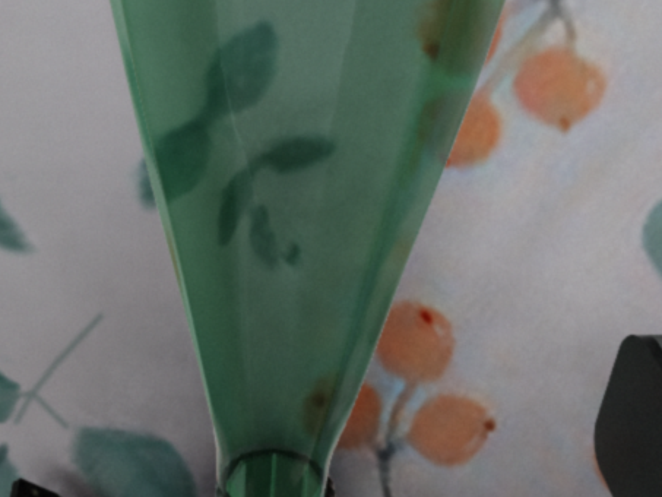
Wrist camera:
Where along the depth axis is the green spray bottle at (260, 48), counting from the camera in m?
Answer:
0.141 metres
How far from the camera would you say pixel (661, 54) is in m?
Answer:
0.226 metres
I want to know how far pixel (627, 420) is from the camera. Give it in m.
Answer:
0.113 metres
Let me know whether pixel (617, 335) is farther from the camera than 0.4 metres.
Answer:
no
